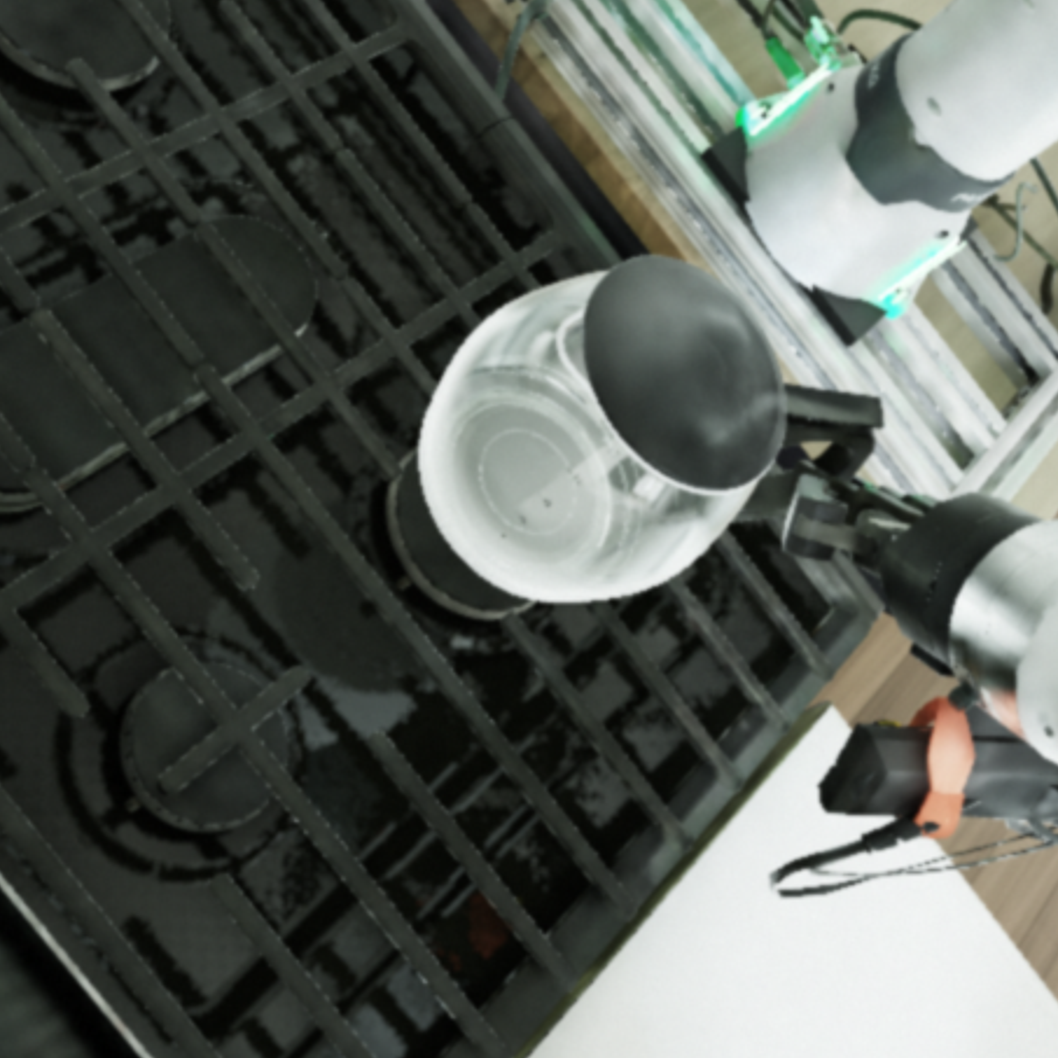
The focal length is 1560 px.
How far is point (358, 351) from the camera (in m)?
0.878
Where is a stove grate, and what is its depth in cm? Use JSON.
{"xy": [818, 659], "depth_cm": 89.5}
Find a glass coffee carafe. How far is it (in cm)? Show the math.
Position in the image: (578, 519)
Edge pixels: (465, 341), (679, 569)
Apparent size = √((679 − 465)² + (569 − 341)²) = 313 px
True size ≈ 14.4 cm
Depth = focal length × true size / apparent size = 1560 × 14.4 / 313 = 71.8 cm
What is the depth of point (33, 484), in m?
0.684
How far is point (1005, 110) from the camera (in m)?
0.940
